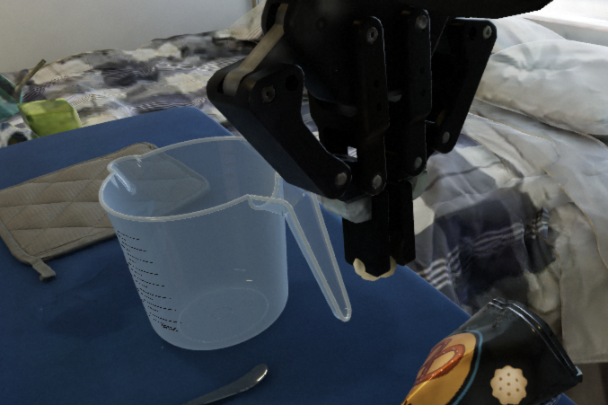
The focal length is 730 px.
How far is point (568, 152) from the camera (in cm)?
137.4
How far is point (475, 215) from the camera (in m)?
1.243
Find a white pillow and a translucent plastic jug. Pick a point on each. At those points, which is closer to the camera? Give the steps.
White pillow: pixel (595, 75), depth ~ 147.2 cm
Translucent plastic jug: pixel (219, 288), depth ~ 48.2 cm
Comparison: 48.2 < 147.2
Closer to the camera: translucent plastic jug
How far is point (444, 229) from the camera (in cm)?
121.1
